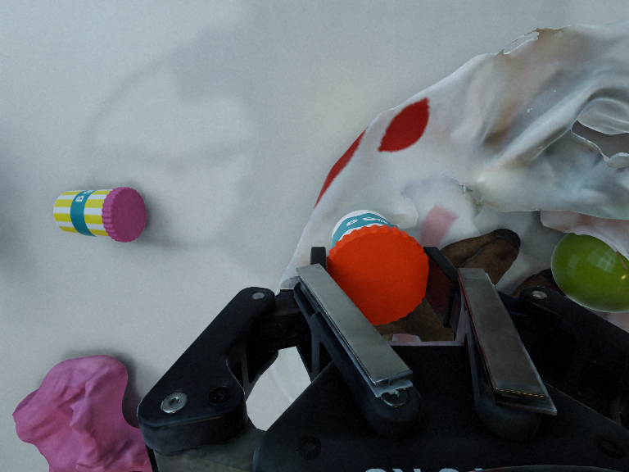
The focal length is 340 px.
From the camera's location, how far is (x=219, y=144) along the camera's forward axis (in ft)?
0.850

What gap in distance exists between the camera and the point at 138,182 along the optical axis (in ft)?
0.890

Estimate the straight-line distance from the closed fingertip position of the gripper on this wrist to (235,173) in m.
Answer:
0.147

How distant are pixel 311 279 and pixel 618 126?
23.1cm

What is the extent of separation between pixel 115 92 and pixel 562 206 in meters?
0.311

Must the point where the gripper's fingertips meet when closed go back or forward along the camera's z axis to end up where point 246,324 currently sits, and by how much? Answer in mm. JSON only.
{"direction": "back", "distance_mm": 69}

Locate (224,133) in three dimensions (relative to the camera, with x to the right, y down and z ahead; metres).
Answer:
(-0.068, -0.078, 0.256)

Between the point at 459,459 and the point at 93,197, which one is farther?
the point at 93,197

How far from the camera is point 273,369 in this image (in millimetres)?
254

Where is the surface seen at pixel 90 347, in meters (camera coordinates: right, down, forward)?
(-0.225, 0.112, 0.338)

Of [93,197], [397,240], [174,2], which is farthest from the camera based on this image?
[93,197]

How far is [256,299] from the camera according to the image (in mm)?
116

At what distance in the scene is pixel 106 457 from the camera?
0.979ft

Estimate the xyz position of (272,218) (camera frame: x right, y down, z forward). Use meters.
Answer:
(-0.035, -0.015, 0.282)

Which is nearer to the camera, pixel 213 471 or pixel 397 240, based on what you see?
pixel 213 471

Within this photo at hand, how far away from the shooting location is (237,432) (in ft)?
0.252

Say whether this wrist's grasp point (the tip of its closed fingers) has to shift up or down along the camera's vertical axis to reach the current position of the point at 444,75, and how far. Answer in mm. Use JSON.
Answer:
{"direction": "up", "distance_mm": 127}

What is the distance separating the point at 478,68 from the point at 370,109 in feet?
0.264

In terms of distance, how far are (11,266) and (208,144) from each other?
0.219 meters

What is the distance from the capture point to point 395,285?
160 mm

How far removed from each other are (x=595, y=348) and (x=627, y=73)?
0.149 meters

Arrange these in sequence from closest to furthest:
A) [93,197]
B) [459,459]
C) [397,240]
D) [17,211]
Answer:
[459,459], [397,240], [93,197], [17,211]

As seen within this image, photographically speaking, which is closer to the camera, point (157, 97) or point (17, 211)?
point (157, 97)

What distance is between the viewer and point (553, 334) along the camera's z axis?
0.122 meters

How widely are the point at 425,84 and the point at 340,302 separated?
0.204 metres

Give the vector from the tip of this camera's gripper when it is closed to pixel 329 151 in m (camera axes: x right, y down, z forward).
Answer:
(-0.018, -0.079, 0.087)

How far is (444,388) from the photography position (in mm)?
82
